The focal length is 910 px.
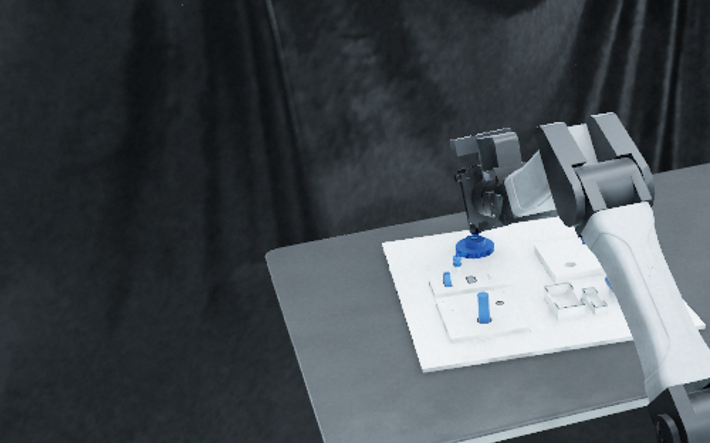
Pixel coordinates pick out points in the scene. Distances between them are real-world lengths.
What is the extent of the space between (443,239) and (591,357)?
0.404 metres

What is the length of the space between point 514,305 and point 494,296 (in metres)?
0.040

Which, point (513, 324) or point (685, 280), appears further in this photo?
point (685, 280)

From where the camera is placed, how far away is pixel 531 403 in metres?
1.106

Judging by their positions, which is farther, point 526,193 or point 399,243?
point 399,243

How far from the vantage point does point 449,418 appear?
3.603ft

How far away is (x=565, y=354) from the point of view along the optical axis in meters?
1.193

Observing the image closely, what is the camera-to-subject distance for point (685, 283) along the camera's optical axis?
52.03 inches

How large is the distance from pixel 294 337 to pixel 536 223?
485mm

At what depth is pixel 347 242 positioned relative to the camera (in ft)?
5.139

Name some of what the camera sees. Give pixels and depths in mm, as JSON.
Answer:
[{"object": "blue peg", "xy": [482, 305], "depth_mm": 1244}, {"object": "large blue gear", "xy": [484, 246], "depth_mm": 1460}]

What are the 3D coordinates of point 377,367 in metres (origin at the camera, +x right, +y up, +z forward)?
(0.029, -0.195, 1.213)

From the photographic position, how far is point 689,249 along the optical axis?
1412mm

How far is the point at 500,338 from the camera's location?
4.040ft

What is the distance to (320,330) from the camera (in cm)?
131.4

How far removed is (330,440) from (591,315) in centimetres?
41.9

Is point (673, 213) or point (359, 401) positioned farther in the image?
point (673, 213)

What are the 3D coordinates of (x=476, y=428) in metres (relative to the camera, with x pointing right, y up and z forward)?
(0.144, -0.245, 1.076)
